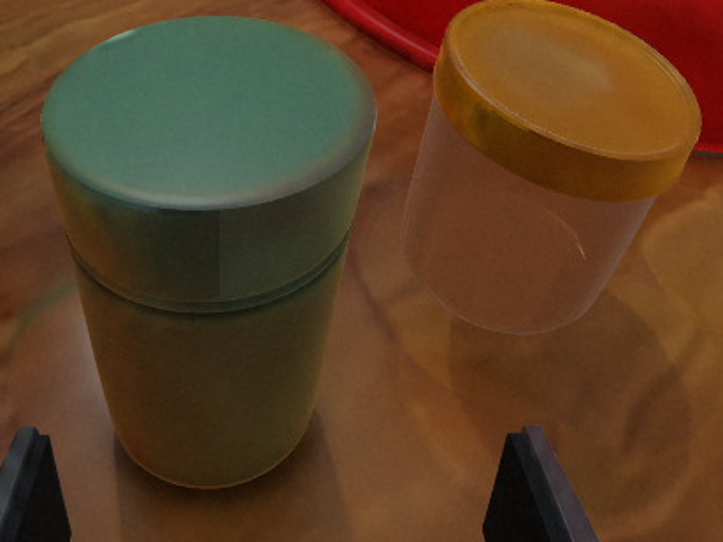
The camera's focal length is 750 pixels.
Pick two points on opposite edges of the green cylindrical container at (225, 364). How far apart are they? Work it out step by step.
Actual size ≈ 5.7 cm
Opposite edges: (96, 368), (324, 361)
Size in the image = √((324 - 96)² + (368 - 361)²) = 228 px
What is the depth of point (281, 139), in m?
0.134
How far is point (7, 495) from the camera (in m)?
0.123
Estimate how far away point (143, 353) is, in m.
0.160
